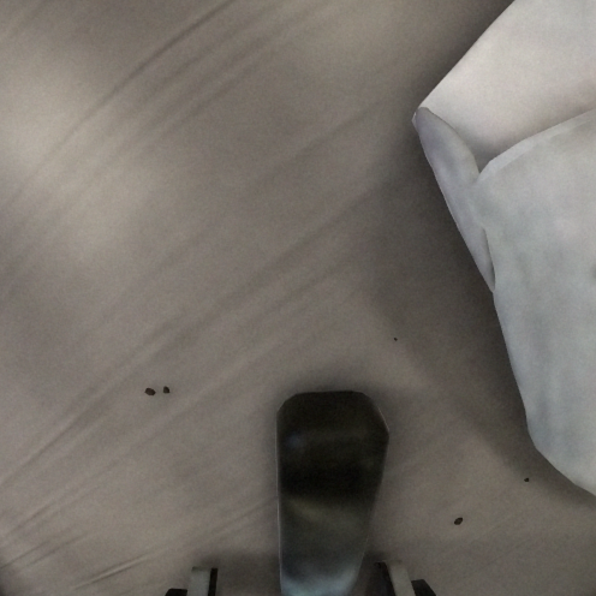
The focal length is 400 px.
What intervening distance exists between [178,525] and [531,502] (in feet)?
0.32

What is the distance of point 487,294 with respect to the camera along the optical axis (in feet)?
0.23

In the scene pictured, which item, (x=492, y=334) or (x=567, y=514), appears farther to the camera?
(x=567, y=514)

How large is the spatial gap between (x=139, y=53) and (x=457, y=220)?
0.176 feet

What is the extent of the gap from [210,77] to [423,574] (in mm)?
134

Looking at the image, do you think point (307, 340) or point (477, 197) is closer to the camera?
point (477, 197)

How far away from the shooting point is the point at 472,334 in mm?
74

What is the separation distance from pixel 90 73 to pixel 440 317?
0.07 meters

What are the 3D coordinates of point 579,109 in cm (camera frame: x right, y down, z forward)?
(4.4, -3.0, 4.8)

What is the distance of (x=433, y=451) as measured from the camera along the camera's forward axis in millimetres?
81

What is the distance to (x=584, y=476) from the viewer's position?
66 millimetres

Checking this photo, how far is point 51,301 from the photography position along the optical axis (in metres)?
0.06

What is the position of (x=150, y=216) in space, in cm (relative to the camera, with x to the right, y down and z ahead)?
(-2.3, -1.4, 6.2)

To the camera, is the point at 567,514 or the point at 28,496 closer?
the point at 28,496

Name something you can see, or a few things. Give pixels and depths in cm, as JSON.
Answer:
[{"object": "utensil", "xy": [323, 564], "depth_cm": 6.9}]

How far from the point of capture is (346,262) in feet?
0.22

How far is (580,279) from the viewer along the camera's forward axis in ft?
0.12

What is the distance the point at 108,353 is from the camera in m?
0.07
